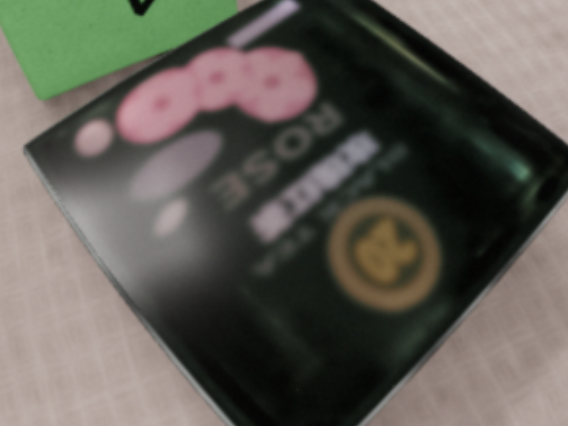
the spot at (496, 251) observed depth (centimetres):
10.6
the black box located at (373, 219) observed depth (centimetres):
11.0
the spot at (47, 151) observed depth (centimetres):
12.0
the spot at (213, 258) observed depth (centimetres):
10.8
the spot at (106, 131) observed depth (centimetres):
12.1
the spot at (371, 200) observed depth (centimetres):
11.2
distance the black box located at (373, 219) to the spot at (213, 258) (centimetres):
3.1
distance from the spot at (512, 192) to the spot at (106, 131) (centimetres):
8.5
